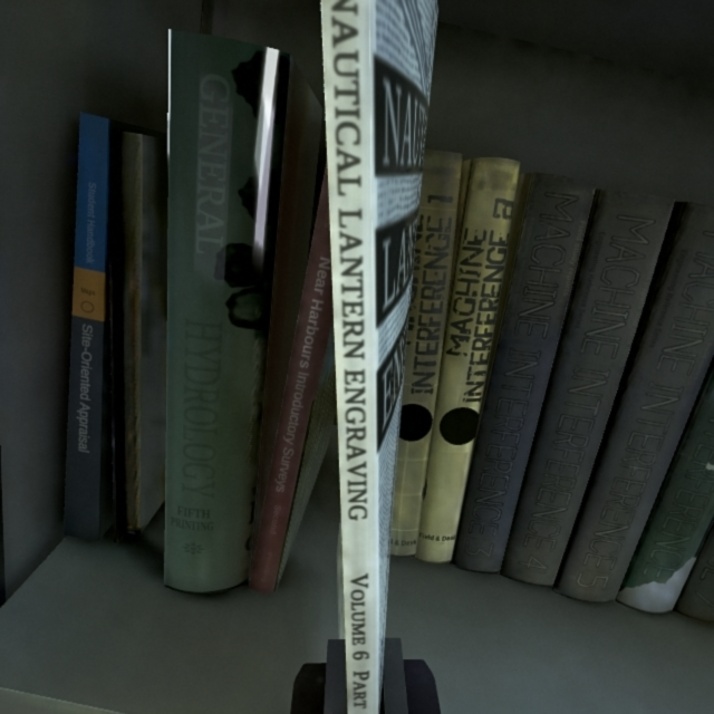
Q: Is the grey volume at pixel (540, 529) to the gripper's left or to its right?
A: right
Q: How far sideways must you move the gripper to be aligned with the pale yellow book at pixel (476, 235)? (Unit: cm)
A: right: 6 cm
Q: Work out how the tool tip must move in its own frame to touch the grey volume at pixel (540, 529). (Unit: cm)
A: right: 12 cm, down: 8 cm and forward: 19 cm
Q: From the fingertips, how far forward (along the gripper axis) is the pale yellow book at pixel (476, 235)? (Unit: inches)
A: 7 in
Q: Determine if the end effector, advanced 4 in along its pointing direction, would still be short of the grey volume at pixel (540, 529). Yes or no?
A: yes
